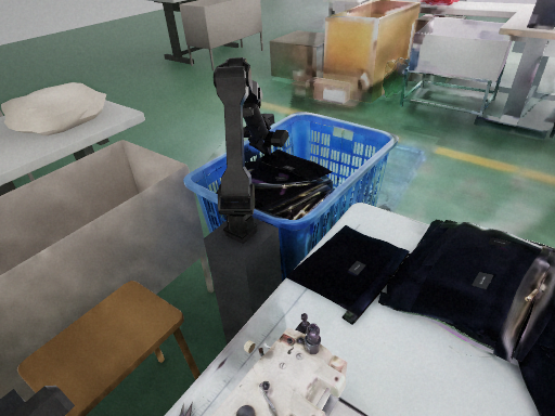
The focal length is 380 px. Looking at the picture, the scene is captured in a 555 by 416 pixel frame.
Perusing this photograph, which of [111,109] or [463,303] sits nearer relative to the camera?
[463,303]

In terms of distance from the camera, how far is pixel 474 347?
69.3 cm

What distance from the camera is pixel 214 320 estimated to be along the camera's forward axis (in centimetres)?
165.6

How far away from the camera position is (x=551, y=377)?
619 mm

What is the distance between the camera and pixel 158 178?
1.545 m

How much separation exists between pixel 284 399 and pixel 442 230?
675 mm

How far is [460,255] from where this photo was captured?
789 millimetres

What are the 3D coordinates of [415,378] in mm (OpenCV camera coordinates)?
(238, 295, 652)

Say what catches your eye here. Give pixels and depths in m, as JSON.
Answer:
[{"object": "black bag", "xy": [283, 158], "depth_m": 1.327}, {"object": "stool", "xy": [69, 365], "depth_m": 0.993}]

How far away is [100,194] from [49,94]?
0.455m

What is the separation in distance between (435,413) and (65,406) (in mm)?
549

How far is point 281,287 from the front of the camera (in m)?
0.832

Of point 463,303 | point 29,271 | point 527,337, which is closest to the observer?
point 527,337

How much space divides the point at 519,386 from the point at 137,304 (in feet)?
3.205

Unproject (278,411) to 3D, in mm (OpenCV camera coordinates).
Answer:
(1, 219, 408)

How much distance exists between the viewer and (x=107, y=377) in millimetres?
963

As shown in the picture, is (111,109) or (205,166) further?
(111,109)

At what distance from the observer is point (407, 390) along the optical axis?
63.6 cm
